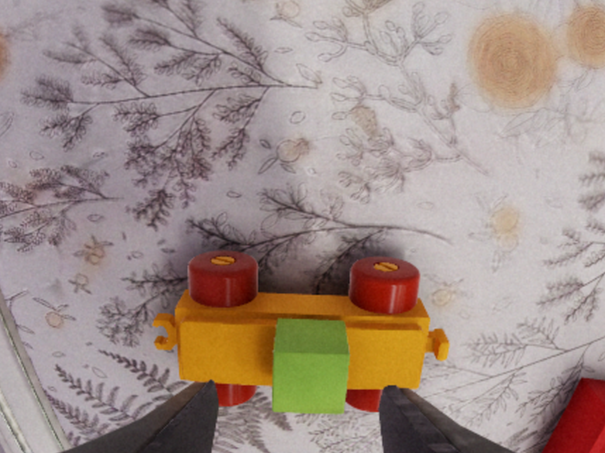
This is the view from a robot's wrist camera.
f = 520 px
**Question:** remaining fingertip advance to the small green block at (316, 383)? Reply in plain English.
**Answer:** That'd be 1.7 centimeters.

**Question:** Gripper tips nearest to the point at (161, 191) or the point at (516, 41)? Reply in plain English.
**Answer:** The point at (161, 191) is the nearer one.

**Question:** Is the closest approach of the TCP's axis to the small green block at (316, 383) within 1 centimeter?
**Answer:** no

